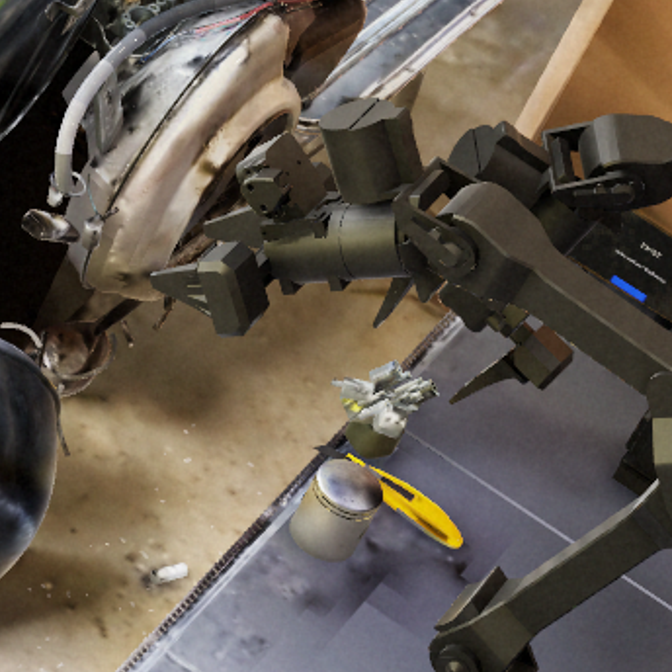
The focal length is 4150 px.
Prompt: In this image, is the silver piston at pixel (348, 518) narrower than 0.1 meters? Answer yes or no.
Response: Yes

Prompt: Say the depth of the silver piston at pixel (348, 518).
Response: 3.4 meters

